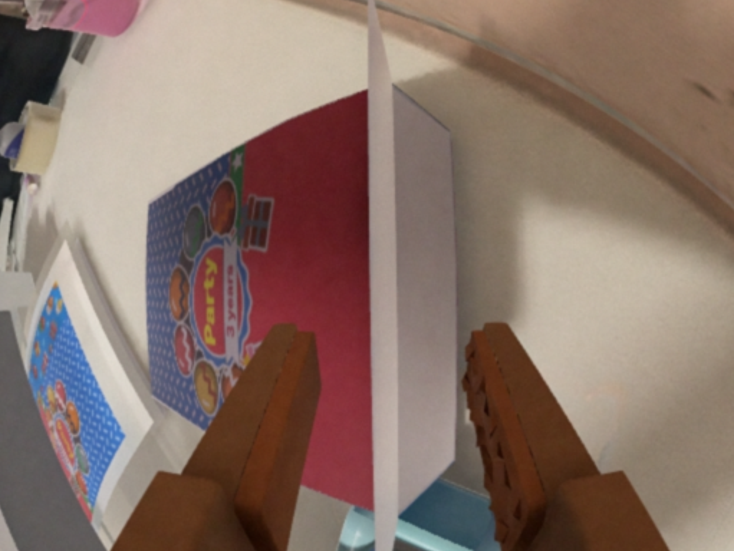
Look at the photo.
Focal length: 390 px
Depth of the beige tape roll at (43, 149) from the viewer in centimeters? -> 36 centimeters
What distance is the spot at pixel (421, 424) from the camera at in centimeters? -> 11 centimeters
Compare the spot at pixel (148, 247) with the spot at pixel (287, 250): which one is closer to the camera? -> The spot at pixel (287, 250)
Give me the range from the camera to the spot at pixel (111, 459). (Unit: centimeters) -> 22 centimeters
